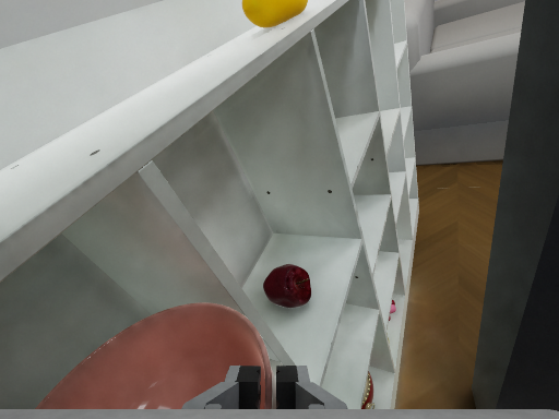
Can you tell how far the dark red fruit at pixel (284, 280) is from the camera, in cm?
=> 43.3 cm
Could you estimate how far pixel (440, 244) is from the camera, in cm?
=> 126.5 cm
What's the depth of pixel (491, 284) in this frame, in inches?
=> 20.1 in
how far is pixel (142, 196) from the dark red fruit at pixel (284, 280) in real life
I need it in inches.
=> 12.0 in
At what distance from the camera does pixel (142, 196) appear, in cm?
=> 16.5 cm
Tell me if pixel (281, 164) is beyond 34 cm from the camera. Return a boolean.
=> true
